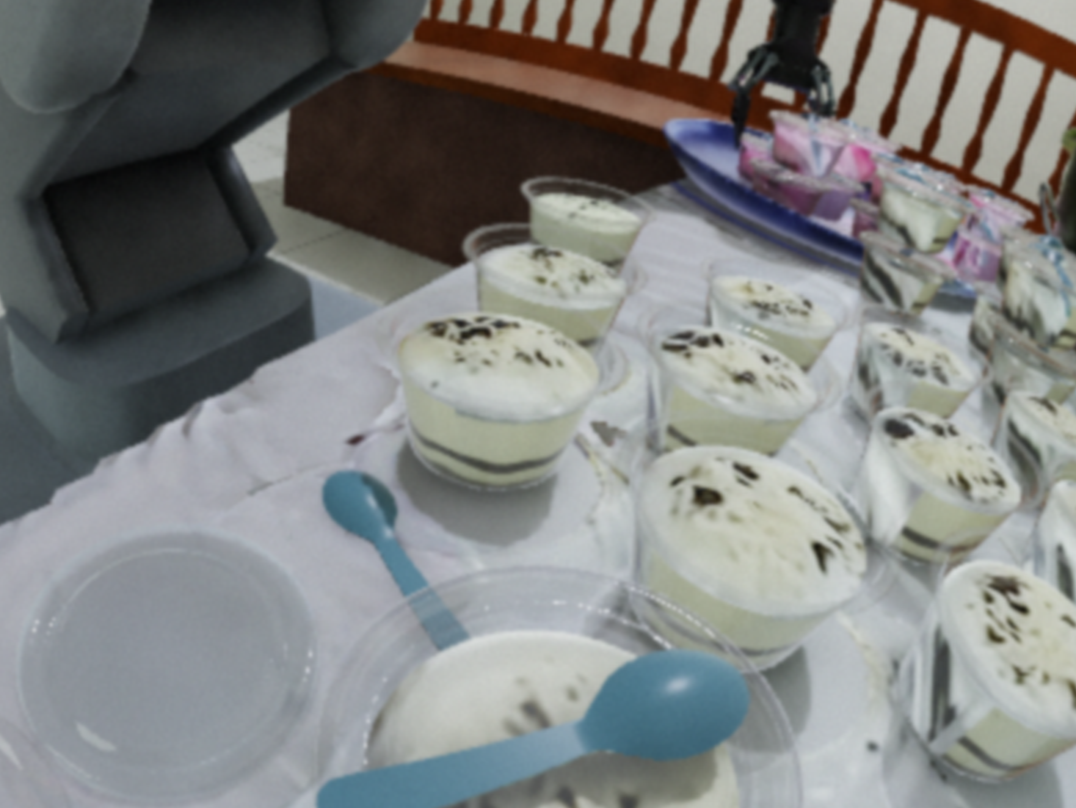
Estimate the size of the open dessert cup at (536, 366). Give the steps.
Real size ≈ 7.2 cm
Endpoints: (406, 411), (617, 340)
Apparent size = √((617 − 406)² + (411 − 340)²) = 223 px
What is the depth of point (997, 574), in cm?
16.9
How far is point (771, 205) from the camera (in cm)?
53.4
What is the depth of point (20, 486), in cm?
31.9
